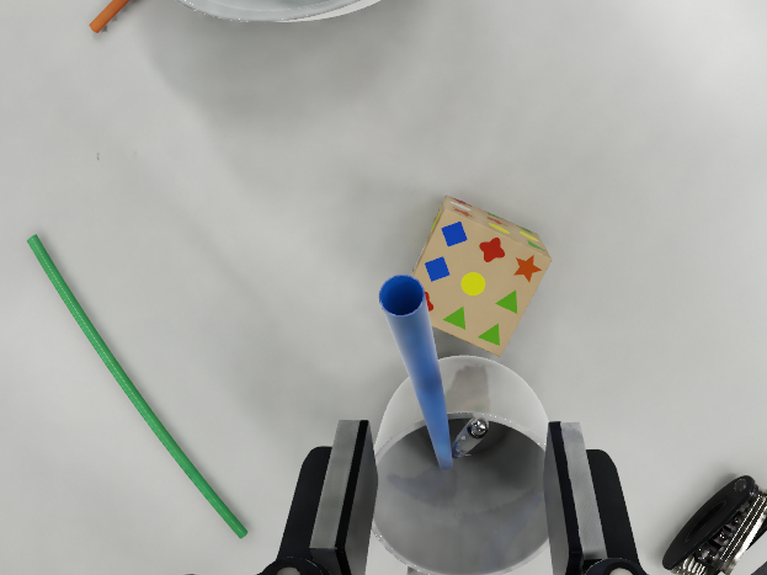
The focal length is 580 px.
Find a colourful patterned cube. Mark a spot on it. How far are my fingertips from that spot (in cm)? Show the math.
Where the fingertips would meet: at (456, 449), depth ≈ 13.4 cm
Colourful patterned cube: at (464, 245), depth ≈ 25.2 cm
Ahead = object depth − fingertip depth = 25.2 − 13.4 = 11.8 cm
Right of the fingertips ≈ 0.2 cm
Down from the fingertips ≈ -7.0 cm
Total distance = √(ahead² + right² + down²) = √(11.8² + 0.2² + (-7.0)²) = 13.7 cm
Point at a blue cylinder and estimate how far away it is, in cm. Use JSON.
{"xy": [410, 302], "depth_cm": 11.2}
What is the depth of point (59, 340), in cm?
32.4
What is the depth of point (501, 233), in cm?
25.1
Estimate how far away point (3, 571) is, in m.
0.411
